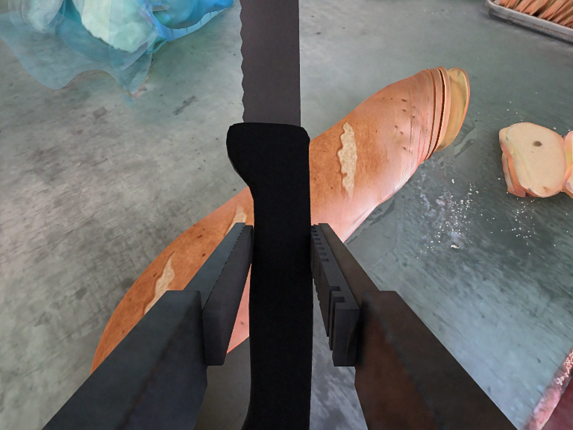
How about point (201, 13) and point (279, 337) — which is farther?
point (201, 13)

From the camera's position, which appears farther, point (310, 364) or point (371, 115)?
point (371, 115)

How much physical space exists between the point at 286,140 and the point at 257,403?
0.089m

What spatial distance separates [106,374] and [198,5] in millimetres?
566

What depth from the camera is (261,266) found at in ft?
0.287

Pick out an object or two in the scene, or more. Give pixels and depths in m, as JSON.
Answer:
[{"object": "baking tray", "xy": [501, 13], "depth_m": 0.520}, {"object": "black handled bread knife", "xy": [278, 274], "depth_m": 0.087}, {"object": "bread slice", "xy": [518, 190], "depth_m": 0.312}]

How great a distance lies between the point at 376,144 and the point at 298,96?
0.690ft

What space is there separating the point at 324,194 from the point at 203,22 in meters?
0.466

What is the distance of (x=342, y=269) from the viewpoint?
0.199 feet

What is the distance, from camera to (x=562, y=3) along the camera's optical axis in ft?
1.593

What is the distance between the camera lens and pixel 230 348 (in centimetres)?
20.2

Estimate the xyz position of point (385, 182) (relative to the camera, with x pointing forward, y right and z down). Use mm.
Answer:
(276, 103, -34)

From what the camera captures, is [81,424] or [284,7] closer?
[81,424]

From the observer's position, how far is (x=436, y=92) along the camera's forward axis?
1.034ft

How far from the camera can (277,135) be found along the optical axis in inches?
3.39

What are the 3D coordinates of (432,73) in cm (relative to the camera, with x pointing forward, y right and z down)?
(33.2, 18.4, -17.8)

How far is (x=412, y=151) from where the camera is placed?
29.2 cm

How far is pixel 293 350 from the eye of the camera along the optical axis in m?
0.088
